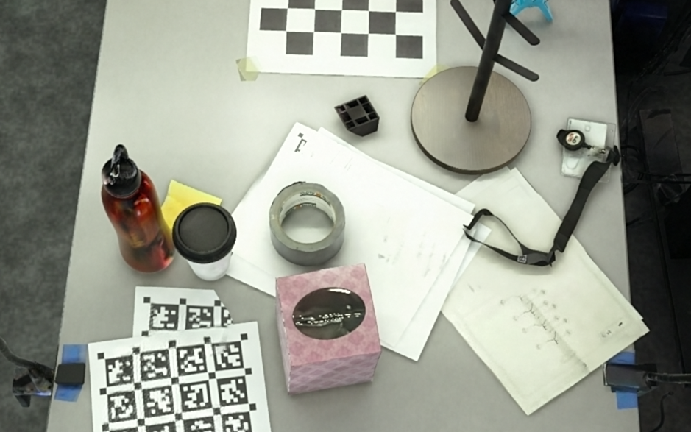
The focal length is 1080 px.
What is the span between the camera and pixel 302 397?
1.388 meters

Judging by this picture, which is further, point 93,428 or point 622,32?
point 622,32

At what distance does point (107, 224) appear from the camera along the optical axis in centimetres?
147.8

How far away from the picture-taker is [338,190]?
1.505 metres

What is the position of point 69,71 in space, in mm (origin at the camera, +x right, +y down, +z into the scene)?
(-623, -327, 2436)

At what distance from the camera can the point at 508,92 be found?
156.8 centimetres

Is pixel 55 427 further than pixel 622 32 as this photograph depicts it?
No

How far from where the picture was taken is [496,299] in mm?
1452

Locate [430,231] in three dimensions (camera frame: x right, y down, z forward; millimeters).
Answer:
(116, 21, 1481)

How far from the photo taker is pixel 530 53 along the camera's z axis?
161.5 cm

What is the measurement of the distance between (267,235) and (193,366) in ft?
0.677

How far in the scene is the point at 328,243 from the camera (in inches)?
55.85

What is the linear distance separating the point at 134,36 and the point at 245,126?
0.742 ft

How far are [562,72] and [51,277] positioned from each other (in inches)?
46.04

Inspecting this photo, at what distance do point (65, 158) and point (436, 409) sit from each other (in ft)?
4.123

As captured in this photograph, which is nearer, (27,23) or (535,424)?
(535,424)

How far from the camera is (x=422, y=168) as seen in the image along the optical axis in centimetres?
153.0
